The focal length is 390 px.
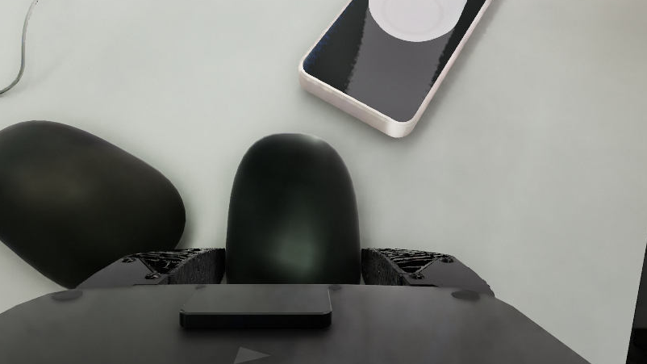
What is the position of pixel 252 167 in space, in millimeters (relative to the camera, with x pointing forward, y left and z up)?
(183, 33, 7)

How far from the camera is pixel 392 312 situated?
0.199ft

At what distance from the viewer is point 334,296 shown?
67 millimetres

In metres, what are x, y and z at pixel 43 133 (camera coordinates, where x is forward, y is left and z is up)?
(0.195, 0.144, 0.025)

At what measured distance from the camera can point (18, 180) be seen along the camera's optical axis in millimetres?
180

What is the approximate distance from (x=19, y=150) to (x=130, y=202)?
65 millimetres

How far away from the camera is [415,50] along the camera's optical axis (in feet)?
0.76

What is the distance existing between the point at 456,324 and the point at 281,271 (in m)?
0.12

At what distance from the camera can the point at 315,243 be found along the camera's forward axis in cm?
16.9

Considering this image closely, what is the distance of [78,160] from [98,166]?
0.035 feet

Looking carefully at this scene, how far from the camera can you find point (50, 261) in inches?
6.76

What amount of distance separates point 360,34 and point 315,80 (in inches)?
1.69

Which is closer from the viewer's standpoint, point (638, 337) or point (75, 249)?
point (75, 249)

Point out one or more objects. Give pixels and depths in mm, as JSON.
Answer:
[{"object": "black mouse", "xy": [67, 220], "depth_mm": 174}]

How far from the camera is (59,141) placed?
0.631ft

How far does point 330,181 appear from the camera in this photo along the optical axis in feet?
0.59

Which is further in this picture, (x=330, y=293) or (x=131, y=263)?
(x=131, y=263)

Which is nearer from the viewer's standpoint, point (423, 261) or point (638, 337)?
point (423, 261)
